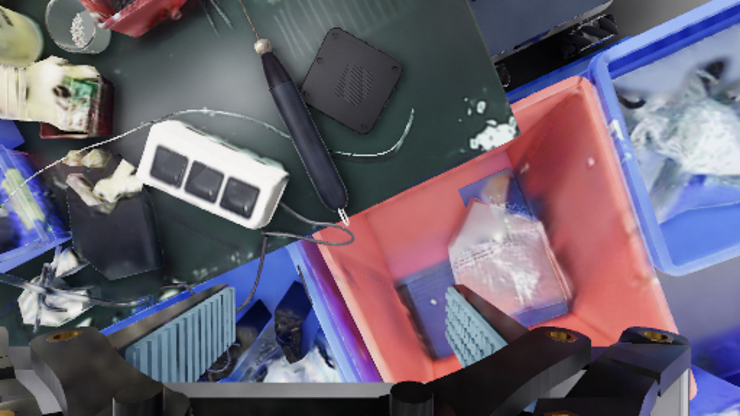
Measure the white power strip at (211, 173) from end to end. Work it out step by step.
Physical size ≈ 17.3 cm
Endpoints: (146, 145), (277, 202)
Size in pixels = √((277 - 146)² + (202 - 145)²) = 143 px
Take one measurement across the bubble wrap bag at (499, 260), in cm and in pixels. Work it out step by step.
Physical size ≈ 30.8 cm
Endpoints: (475, 198), (520, 313)
Size in pixels = √((520 - 475)² + (313 - 198)²) = 123 px
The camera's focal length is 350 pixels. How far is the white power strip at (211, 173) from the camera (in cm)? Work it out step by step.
Distance from the camera = focal length × physical size / size in pixels = 350 × 17.3 / 143 = 42.3 cm
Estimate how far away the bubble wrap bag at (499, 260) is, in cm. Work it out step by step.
Distance from the camera = focal length × physical size / size in pixels = 350 × 30.8 / 123 = 87.6 cm
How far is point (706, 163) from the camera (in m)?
0.606
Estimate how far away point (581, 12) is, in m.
0.835
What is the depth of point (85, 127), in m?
0.431
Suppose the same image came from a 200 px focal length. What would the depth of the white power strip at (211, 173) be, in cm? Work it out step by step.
Distance from the camera = focal length × physical size / size in pixels = 200 × 17.3 / 143 = 24.2 cm
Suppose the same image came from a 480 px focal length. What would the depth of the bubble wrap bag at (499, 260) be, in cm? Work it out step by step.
Distance from the camera = focal length × physical size / size in pixels = 480 × 30.8 / 123 = 120.2 cm
